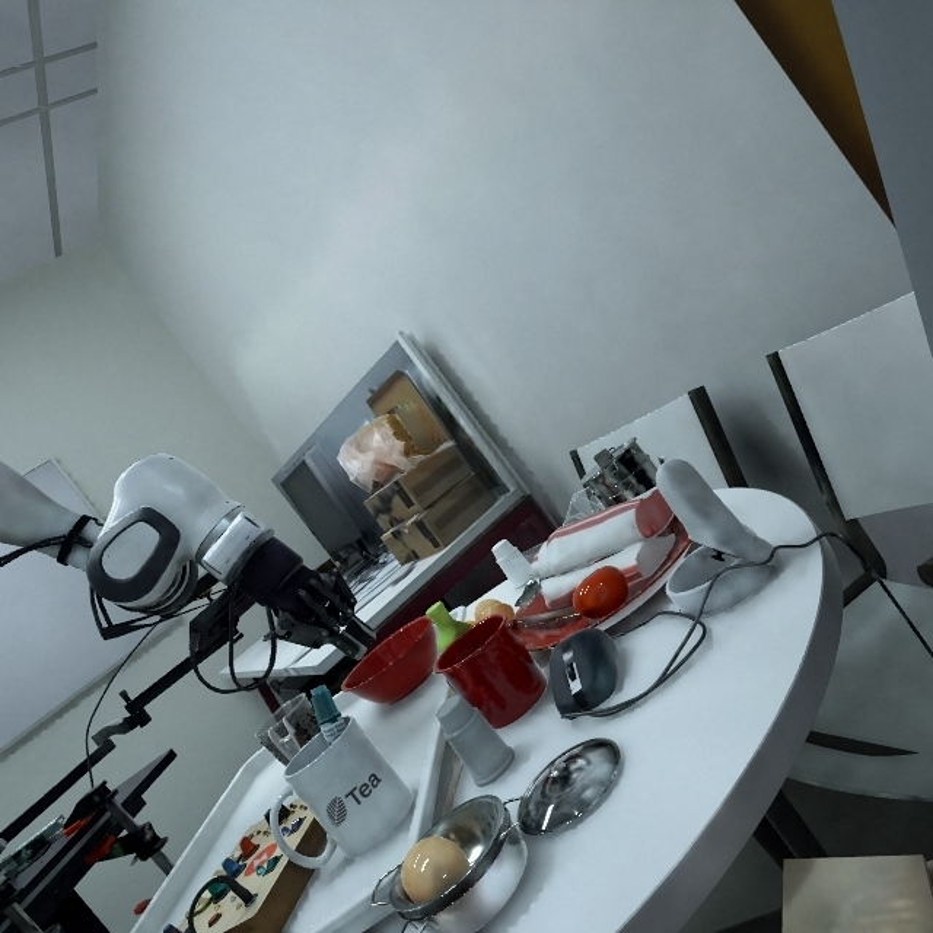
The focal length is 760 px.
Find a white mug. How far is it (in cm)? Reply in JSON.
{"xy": [360, 808], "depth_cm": 67.9}
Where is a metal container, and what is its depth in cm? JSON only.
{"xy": [487, 824], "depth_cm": 55.2}
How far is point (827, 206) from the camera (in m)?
1.182
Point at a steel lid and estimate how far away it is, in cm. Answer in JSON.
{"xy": [560, 789], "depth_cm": 54.7}
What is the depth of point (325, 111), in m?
1.910
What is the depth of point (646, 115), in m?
1.308
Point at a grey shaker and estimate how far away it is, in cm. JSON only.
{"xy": [468, 745], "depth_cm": 65.0}
